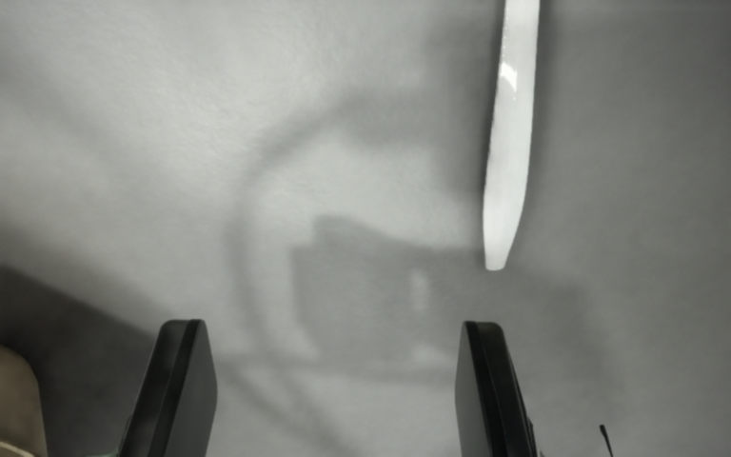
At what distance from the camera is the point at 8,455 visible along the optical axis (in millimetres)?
149

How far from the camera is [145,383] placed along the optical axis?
0.106 meters

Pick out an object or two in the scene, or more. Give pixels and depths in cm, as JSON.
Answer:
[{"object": "fork", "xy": [512, 167], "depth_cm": 15.0}]

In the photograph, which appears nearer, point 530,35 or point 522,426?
point 522,426

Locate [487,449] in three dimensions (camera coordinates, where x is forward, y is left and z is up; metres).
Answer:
(0.097, -0.017, -0.031)

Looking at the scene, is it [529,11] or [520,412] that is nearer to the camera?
[520,412]

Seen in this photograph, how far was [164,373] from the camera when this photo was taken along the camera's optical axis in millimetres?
108

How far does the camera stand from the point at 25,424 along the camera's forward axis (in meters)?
0.169

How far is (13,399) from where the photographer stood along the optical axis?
173 mm

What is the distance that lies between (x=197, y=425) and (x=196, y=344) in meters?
0.014

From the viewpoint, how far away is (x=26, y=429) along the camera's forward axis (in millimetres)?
168

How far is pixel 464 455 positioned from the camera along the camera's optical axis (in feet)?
0.384

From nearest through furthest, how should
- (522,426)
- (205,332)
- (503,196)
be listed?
(522,426) → (205,332) → (503,196)

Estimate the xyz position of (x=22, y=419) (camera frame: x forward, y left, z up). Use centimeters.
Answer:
(16.9, 8.5, -4.7)

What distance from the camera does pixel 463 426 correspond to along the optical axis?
0.392 ft

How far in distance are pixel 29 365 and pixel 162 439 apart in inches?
4.61
